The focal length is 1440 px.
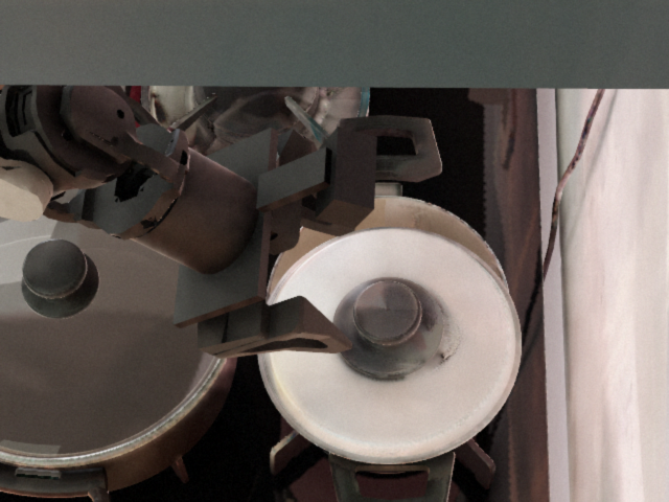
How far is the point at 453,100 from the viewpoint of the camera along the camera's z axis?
1205mm

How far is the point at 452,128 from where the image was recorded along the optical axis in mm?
1193

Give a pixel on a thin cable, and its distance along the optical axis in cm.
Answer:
(586, 128), 100.7 cm

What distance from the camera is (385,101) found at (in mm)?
1204

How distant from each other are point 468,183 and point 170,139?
0.479 meters

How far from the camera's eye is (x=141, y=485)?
1.059 m

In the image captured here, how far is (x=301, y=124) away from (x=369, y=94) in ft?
0.209

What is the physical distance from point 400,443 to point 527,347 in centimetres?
25.0

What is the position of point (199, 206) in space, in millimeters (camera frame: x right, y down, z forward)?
(-70, -23, 740)

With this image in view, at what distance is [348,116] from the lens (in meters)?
1.192

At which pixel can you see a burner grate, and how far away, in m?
[467, 449], 1.028 m

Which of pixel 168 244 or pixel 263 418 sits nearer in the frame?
pixel 168 244

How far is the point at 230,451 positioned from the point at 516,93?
0.389 metres

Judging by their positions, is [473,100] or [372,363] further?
[473,100]

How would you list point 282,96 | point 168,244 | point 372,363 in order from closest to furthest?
point 168,244 → point 372,363 → point 282,96

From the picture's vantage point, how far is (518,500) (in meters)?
1.055

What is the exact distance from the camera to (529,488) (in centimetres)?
105.9

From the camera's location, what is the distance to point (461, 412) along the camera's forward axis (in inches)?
35.17

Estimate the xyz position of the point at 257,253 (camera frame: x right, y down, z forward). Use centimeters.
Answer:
(-4.0, 0.1, 75.7)
